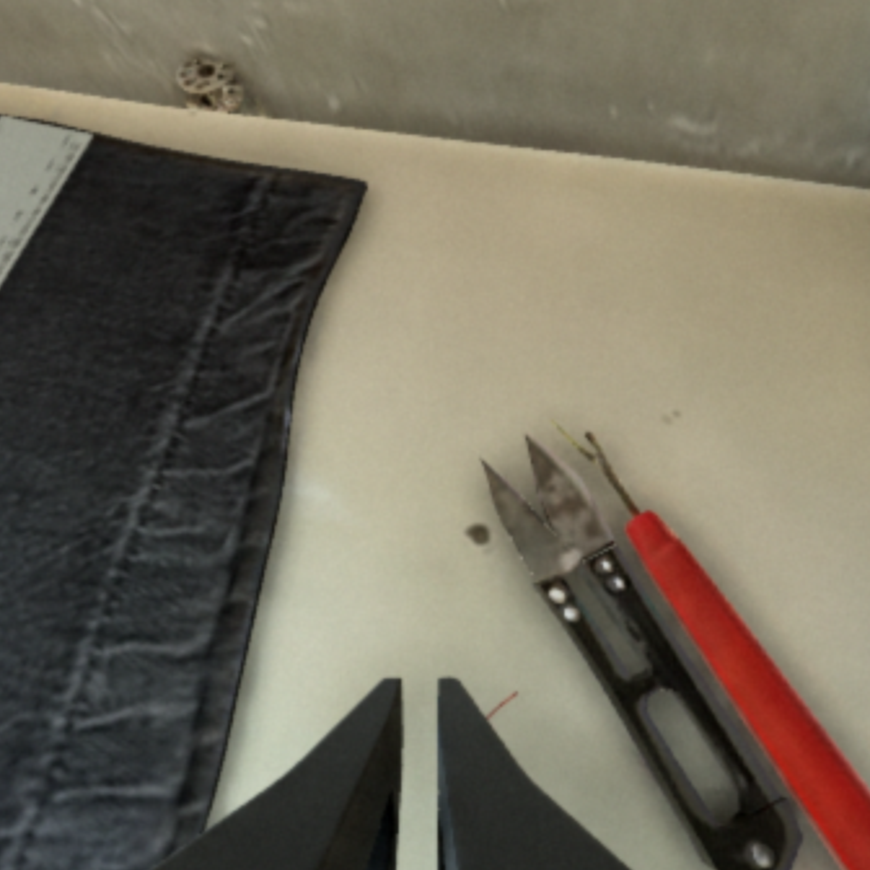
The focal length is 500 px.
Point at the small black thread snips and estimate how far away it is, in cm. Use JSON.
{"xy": [770, 822], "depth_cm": 10.5}
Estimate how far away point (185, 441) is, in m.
0.133
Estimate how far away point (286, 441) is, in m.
0.135
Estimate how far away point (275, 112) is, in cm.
19.8
